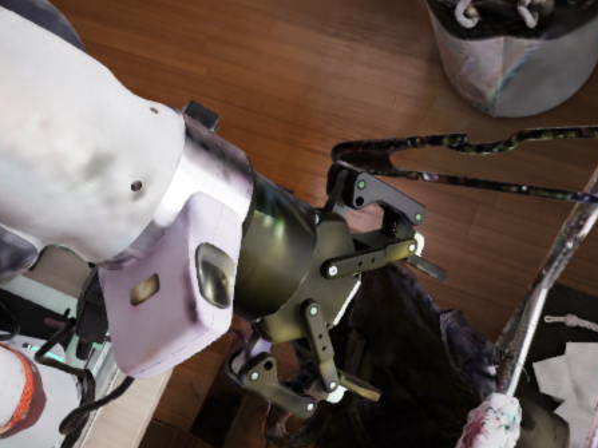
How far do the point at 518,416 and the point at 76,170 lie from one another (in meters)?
0.881

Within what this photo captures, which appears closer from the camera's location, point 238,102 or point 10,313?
point 10,313

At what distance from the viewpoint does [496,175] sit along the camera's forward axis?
2161 millimetres

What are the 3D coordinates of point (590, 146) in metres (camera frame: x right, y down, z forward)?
(0.672, -0.179, 2.161)

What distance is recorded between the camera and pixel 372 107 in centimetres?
224.7

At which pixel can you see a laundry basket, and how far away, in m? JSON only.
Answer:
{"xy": [542, 56], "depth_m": 1.982}

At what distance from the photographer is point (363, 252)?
0.543 metres

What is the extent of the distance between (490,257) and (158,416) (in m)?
0.822

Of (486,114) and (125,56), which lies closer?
(486,114)

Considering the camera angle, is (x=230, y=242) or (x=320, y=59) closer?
(x=230, y=242)

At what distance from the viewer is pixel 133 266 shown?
45.5 cm

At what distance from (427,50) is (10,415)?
4.847 feet

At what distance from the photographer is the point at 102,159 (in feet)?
1.374

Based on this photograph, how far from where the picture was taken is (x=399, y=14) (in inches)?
91.31

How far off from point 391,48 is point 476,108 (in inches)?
10.25

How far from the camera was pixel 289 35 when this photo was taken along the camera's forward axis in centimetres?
233.1

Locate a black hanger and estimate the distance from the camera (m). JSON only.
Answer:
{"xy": [379, 151], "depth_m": 0.638}

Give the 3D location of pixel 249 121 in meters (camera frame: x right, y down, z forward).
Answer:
(-0.120, -0.250, 2.269)

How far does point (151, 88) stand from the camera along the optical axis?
7.622ft
